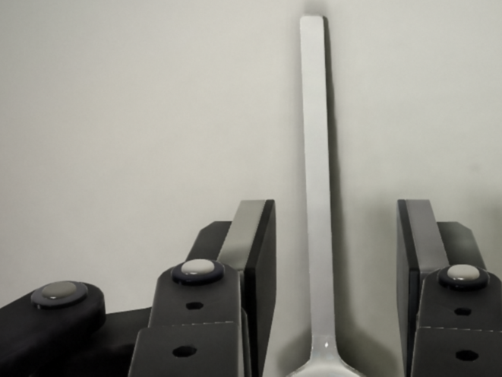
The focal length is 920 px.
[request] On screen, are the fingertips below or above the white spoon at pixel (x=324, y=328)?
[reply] above
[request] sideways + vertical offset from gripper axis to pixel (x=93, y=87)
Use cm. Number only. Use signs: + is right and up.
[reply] [-6.1, 2.1]
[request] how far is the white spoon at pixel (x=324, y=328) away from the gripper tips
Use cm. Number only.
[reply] 8.0
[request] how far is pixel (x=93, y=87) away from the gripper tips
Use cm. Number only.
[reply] 8.3
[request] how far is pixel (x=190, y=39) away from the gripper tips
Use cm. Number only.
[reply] 6.8
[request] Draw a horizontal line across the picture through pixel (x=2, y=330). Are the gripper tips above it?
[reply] yes
